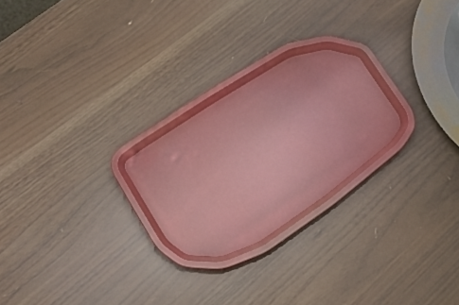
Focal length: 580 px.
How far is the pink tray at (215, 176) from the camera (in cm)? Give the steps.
Real span ≈ 25.9 cm
Edge pixels: (145, 229), (388, 74)
Apparent span = sqrt((388 - 145)^2 + (229 - 74)^2) = 288 px
Distance = focal length * real span / apparent span = 580 * 25.9 / 288 = 52.2 cm
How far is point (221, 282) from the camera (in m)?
0.49
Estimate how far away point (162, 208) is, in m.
0.51
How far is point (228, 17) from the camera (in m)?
0.56
